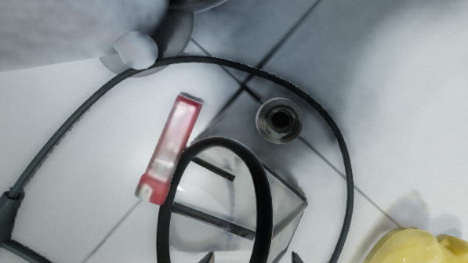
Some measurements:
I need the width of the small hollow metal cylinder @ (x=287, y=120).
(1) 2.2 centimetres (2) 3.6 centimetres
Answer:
(2) 3.6 centimetres
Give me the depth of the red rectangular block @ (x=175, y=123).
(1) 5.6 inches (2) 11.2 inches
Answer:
(2) 11.2 inches
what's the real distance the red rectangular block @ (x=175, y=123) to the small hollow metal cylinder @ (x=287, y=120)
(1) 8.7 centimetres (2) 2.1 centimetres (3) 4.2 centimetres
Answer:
(1) 8.7 centimetres
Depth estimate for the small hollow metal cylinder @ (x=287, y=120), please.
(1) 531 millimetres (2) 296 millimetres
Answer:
(2) 296 millimetres
